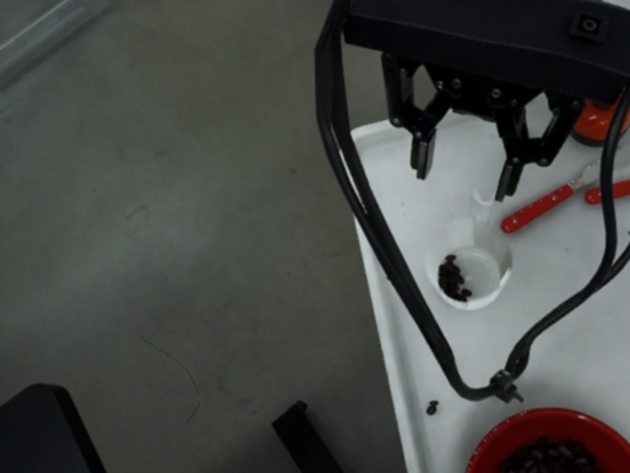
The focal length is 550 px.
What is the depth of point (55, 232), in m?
1.528
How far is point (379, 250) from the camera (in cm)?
24.5
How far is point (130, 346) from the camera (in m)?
1.390
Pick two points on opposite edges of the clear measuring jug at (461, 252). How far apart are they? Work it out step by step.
Physical size ≈ 8.0 cm
Opposite edges: (424, 263), (507, 240)
Size in pixels = √((507 − 424)² + (263 − 240)²) = 86 px
